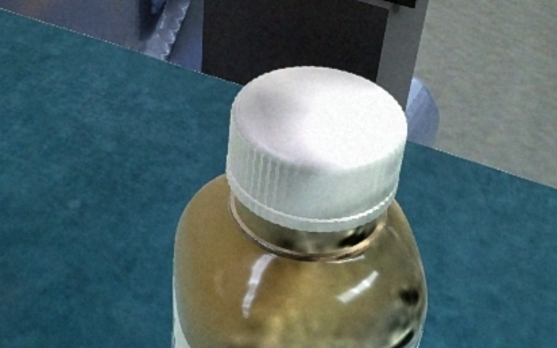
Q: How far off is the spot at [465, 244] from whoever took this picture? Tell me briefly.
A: Roughly 0.451 metres.
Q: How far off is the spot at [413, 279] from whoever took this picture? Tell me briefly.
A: Roughly 0.222 metres.
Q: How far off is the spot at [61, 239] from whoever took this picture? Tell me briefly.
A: Roughly 0.431 metres.
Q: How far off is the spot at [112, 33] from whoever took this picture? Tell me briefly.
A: Roughly 0.794 metres.
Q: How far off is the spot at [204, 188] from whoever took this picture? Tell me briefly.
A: Roughly 0.241 metres.
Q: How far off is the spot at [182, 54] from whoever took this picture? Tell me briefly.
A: Roughly 0.836 metres.
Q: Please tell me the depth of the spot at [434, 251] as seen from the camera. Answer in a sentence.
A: The depth is 0.446 metres.
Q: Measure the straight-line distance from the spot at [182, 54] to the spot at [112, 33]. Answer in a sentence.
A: That's roughly 0.071 metres.
